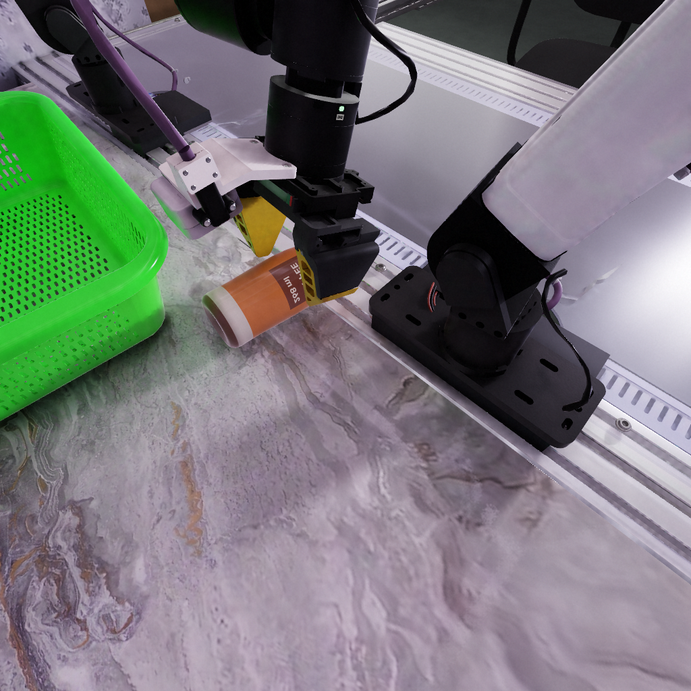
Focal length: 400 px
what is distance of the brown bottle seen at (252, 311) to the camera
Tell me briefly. It's about 0.339 metres away.
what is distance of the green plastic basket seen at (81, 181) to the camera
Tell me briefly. It's about 0.435 metres away.
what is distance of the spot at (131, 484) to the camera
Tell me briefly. It's about 0.307 metres away.
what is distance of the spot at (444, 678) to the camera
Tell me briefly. It's about 0.242 metres away.
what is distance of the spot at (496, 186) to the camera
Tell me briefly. It's about 0.209 metres away.
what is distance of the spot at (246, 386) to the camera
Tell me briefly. It's about 0.353 metres away.
